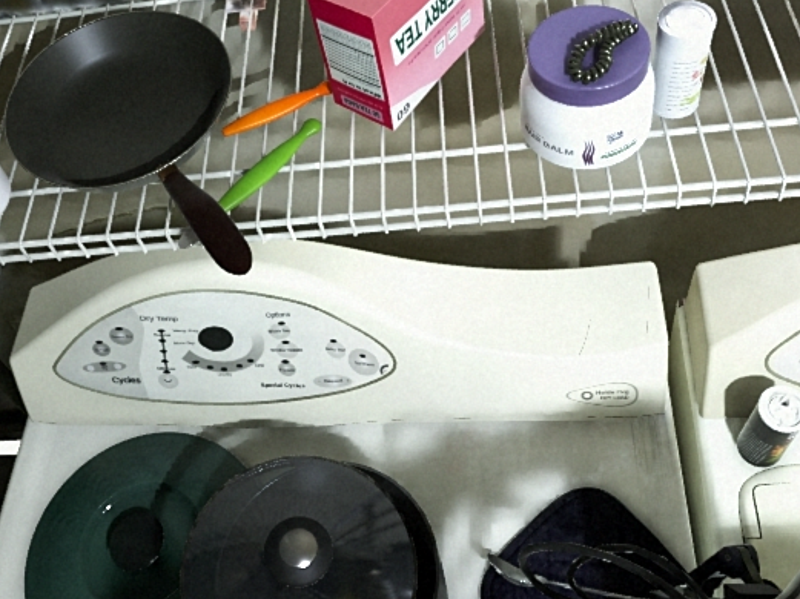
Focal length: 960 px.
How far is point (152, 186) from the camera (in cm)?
124.7
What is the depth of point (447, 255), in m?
1.367
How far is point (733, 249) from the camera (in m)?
1.344
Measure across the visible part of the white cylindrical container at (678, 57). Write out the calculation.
True span ≈ 9.8 cm
Endpoints: (665, 118), (691, 0)
Span in pixels = √((691 - 665)² + (118 - 0)²) = 121 px
